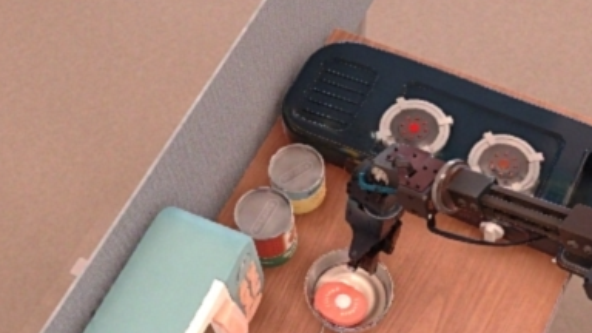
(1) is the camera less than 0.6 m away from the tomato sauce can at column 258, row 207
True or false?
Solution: false
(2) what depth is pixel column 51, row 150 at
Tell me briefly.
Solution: That's 1.959 m.
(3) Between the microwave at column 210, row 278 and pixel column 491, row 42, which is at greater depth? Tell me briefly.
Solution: My answer is pixel column 491, row 42.
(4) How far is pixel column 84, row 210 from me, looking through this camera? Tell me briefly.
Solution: It's 1.872 m away.
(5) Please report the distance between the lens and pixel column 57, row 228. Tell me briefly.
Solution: Looks like 1.853 m.
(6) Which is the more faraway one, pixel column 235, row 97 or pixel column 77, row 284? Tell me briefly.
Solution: The farther one is pixel column 235, row 97.
